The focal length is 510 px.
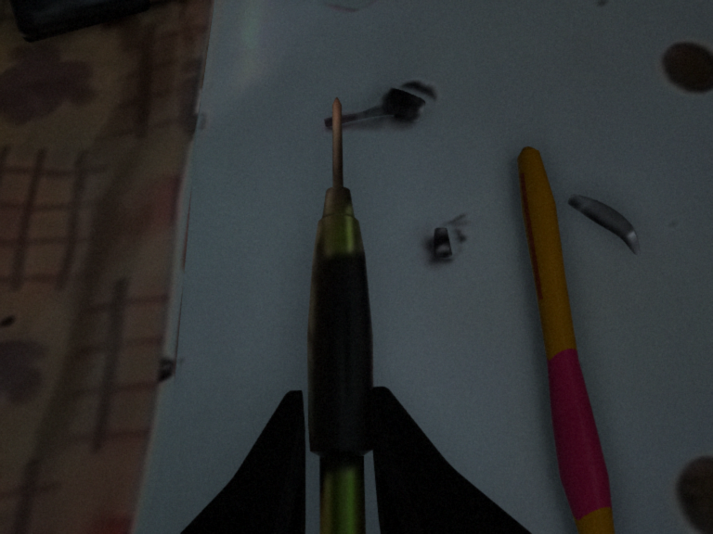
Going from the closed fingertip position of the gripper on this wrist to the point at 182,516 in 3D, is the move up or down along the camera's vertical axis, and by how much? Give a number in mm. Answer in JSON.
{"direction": "down", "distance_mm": 41}

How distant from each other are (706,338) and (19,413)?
0.708 ft

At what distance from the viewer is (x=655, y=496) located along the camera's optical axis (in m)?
0.152

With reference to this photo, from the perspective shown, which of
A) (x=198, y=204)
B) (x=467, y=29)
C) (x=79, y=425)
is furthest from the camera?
(x=467, y=29)

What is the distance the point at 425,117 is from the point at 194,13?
9.8cm

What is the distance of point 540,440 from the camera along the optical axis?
156 mm

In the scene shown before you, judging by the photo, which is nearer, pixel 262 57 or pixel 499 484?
pixel 499 484

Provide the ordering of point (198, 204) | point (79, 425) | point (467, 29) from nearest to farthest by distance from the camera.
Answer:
point (79, 425), point (198, 204), point (467, 29)

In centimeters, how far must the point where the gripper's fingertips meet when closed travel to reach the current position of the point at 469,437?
6.4

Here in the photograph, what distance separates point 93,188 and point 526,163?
14.7cm

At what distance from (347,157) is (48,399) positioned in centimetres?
12.2

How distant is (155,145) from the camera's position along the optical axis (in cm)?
18.0

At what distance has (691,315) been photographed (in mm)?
169

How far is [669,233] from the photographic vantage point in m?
0.178

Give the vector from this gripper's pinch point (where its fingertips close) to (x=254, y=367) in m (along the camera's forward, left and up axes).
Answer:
(0.050, 0.028, -0.001)

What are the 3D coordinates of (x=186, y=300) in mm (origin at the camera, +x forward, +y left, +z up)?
(165, 55, -11)

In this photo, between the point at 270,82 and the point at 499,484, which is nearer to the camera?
the point at 499,484

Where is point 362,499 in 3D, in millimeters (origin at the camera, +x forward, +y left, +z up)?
(101, -1, -46)

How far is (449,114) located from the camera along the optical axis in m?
0.189

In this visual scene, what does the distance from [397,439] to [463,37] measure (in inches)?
6.69

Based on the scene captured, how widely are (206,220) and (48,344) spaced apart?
0.202ft

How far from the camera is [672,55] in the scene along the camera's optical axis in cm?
20.1

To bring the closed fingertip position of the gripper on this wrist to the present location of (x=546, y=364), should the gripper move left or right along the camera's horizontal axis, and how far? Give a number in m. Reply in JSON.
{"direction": "right", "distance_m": 0.064}

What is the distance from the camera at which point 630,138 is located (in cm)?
18.9

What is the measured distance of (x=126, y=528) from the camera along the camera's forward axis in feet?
0.472

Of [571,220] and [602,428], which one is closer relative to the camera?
[602,428]

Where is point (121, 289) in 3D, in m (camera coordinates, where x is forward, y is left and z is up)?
(0.164, 0.076, -0.007)
